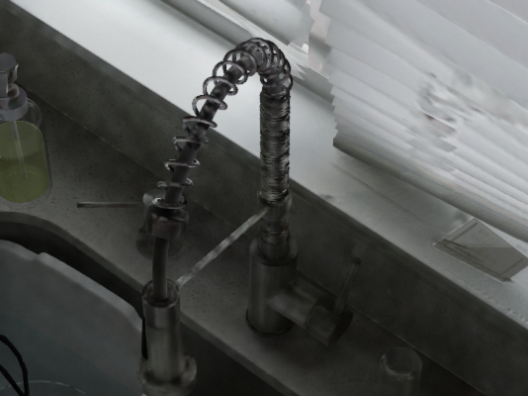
Quick question, how long is the flat translucent panel (metres)?
Answer:
0.07
Of the soap dispenser pump @ (6, 109) and the tap spout @ (167, 377), which lies nearer to the camera?
Answer:
tap spout
